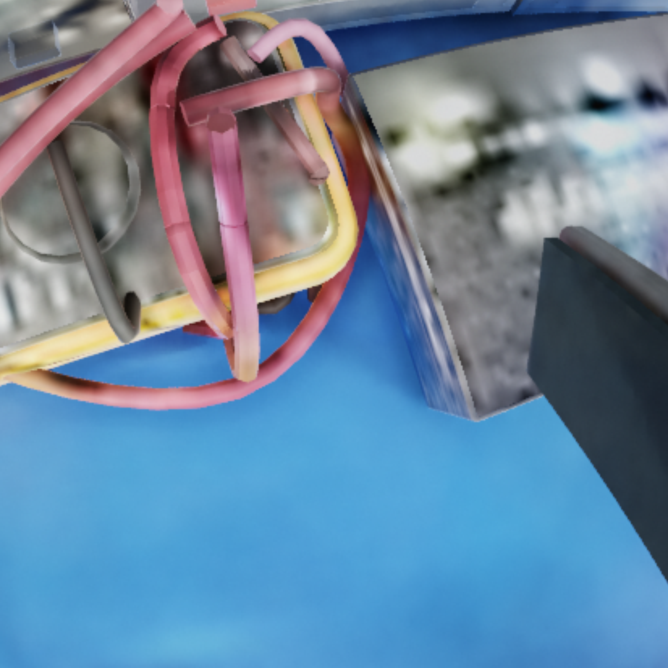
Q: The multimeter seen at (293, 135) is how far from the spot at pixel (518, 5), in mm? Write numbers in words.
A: One hundred twenty-seven millimetres.
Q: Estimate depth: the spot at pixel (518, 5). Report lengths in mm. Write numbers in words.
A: Two hundred seventeen millimetres.
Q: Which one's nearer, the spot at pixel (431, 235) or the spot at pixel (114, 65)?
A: The spot at pixel (114, 65).
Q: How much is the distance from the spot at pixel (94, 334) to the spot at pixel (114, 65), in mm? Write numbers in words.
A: Seventy-four millimetres.
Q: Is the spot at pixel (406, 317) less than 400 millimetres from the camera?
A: Yes.
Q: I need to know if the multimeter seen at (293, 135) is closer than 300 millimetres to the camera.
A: Yes.
